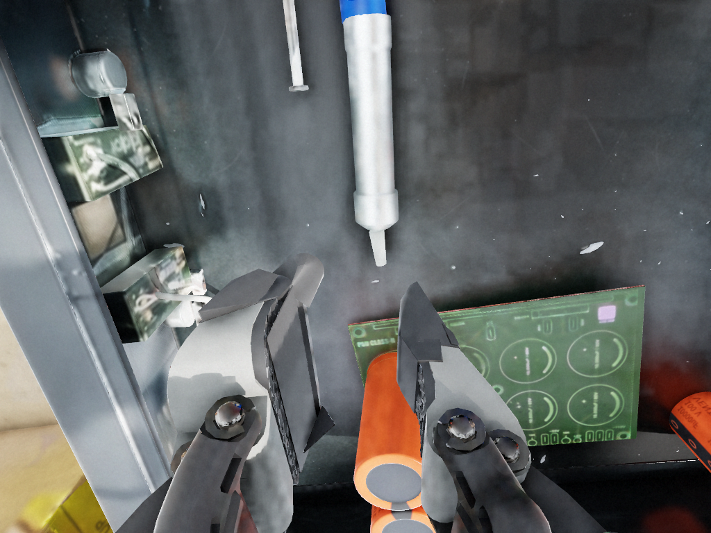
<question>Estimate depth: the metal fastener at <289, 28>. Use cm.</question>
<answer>~17.4 cm</answer>
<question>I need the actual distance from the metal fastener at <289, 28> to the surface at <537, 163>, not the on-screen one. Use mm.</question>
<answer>~126 mm</answer>
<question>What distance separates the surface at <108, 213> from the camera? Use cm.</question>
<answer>~19.2 cm</answer>
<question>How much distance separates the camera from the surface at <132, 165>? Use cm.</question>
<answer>~17.7 cm</answer>
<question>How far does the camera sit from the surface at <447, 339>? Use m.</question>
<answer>~0.108 m</answer>
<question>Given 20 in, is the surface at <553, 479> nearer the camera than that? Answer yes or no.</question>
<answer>yes</answer>
